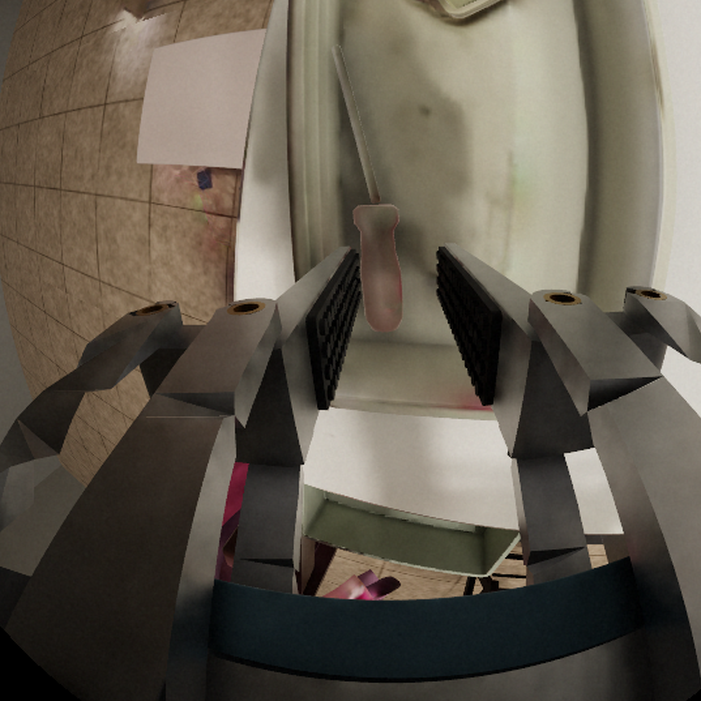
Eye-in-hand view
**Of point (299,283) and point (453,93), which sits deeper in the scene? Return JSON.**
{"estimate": "point (453,93)"}

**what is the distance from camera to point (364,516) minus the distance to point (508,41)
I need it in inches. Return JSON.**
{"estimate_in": 11.1}

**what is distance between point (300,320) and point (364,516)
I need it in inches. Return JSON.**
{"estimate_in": 14.6}

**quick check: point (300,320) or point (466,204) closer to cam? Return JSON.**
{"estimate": "point (300,320)"}

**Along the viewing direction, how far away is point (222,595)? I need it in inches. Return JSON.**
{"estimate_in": 0.7}

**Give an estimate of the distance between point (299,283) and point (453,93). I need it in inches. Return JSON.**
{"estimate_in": 4.2}

